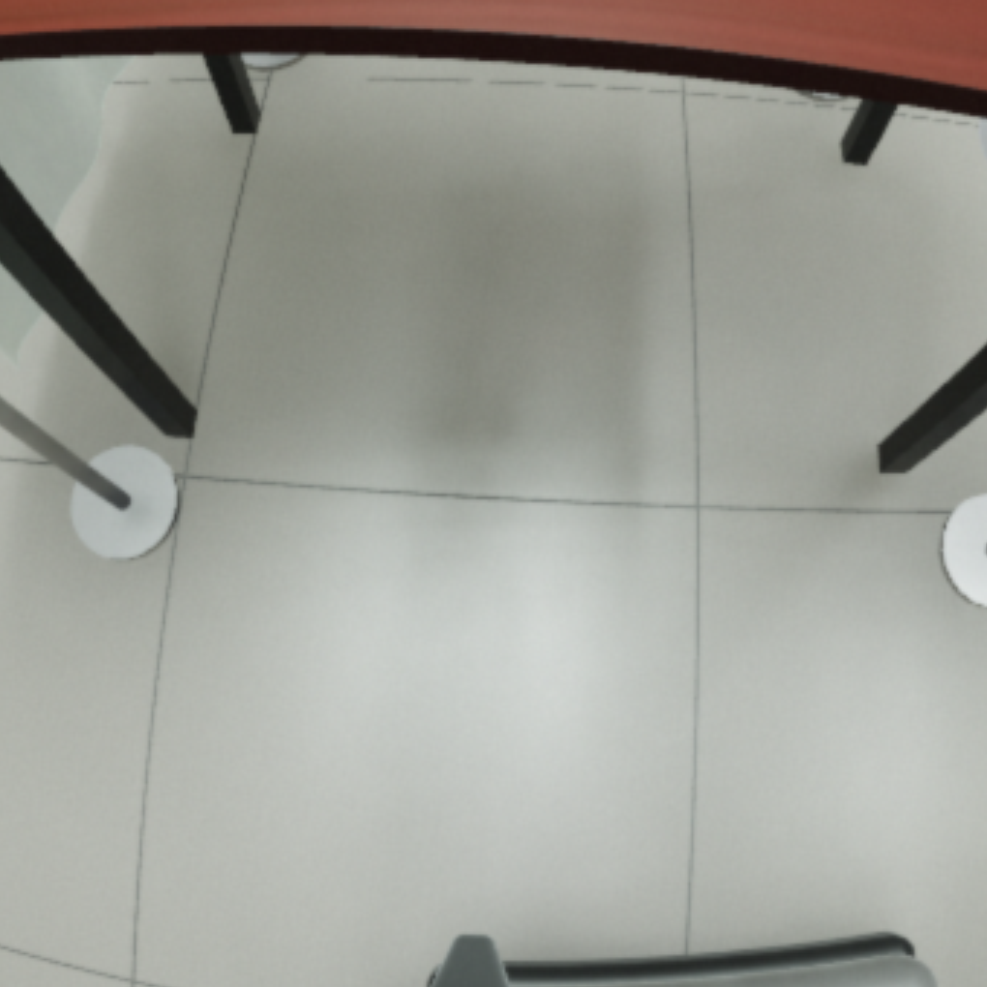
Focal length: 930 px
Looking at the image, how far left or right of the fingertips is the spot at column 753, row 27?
right 106 millimeters
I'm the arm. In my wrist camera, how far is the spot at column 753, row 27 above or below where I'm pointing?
up 136 millimeters
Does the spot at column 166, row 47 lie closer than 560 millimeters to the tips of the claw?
yes
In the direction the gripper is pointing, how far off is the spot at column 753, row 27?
313 millimeters
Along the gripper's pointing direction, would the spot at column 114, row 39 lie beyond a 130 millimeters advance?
yes
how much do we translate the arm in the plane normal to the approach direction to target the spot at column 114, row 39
left 173 millimeters / up 138 millimeters
